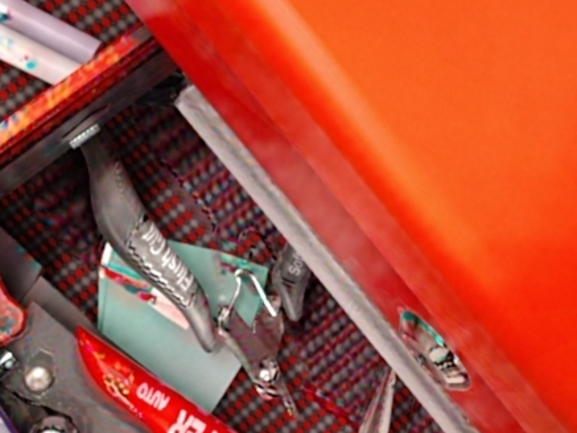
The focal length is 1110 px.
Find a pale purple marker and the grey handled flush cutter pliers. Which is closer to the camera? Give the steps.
Pale purple marker: pixel (60, 32), depth ≈ 27.7 cm
Grey handled flush cutter pliers: pixel (123, 211), depth ≈ 31.6 cm
Comparison: 27.7 < 31.6
Answer: pale purple marker
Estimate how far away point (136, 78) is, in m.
0.27
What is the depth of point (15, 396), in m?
0.30
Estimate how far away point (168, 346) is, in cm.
32.1
